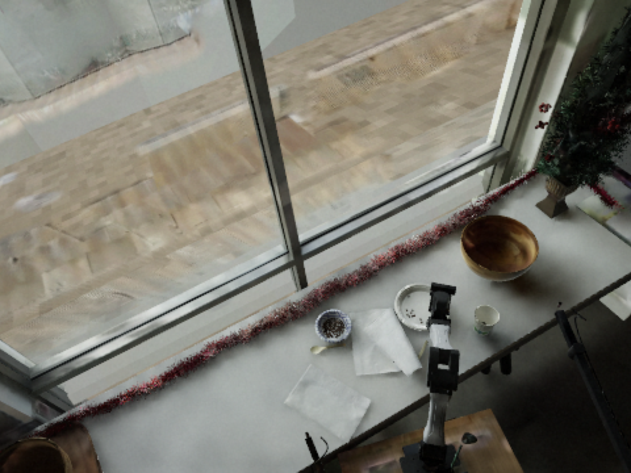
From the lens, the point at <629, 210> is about 2.2m away.
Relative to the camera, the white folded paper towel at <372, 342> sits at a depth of 1.9m.
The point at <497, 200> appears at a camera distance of 2.3m.
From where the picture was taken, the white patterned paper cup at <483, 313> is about 1.9m away.
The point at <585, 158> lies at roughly 1.9m from the camera.
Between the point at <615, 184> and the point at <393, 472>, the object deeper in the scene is the point at <615, 184>.
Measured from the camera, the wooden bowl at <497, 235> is 2.1m away.
